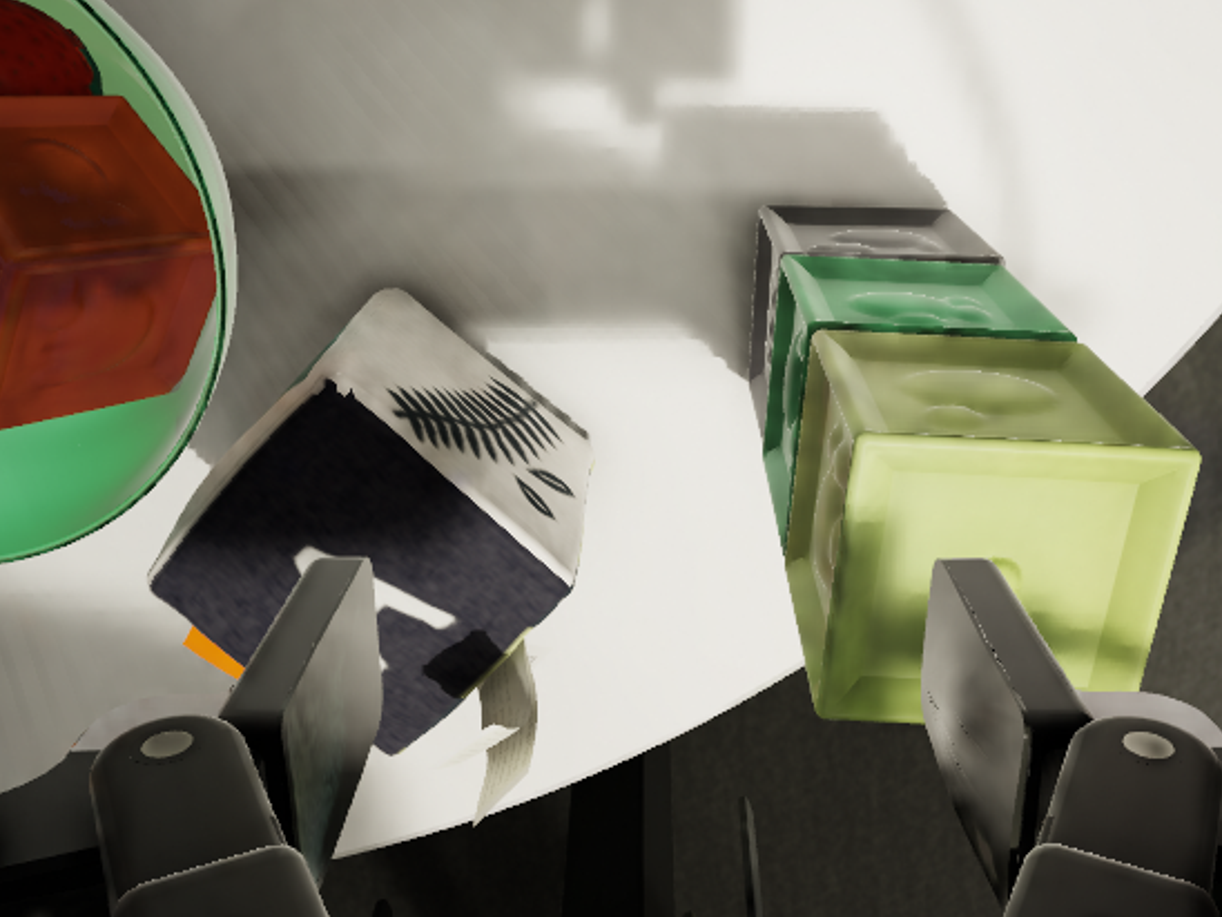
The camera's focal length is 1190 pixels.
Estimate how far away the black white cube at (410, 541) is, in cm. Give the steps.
True size ≈ 8.3 cm
Edge pixels: (243, 437), (540, 622)
Size in the image = √((540 − 243)² + (622 − 437)²) = 350 px
Distance from the camera = focal length × true size / size in the image = 1190 × 8.3 / 350 = 28.2 cm
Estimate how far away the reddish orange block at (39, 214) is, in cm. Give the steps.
True size ≈ 7.5 cm
Edge pixels: (39, 96), (39, 421)
Size in the image = 421 − 96 = 325 px
Distance from the camera = focal length × true size / size in the image = 1190 × 7.5 / 325 = 27.5 cm
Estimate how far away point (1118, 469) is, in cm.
18.6
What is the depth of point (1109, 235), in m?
0.335
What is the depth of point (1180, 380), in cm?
115.2
